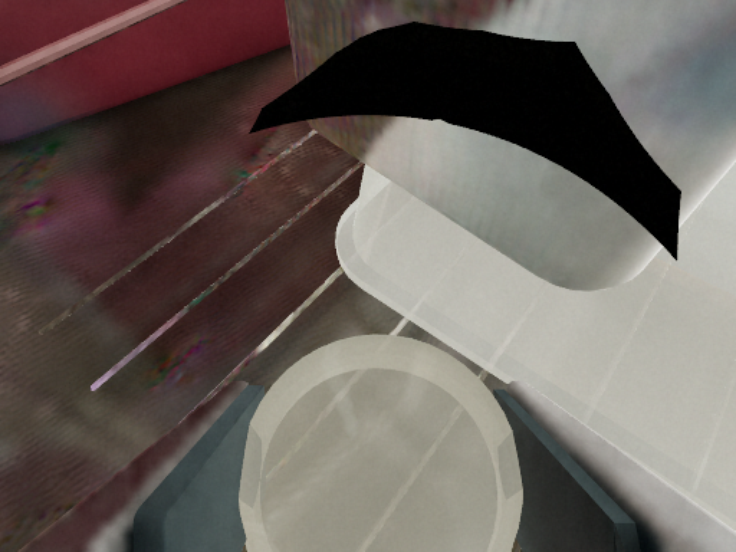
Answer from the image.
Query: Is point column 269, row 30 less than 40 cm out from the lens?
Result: Yes.
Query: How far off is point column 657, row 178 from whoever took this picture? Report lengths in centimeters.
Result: 1.5 cm.
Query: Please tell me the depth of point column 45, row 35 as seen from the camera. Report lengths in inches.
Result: 7.6 in.
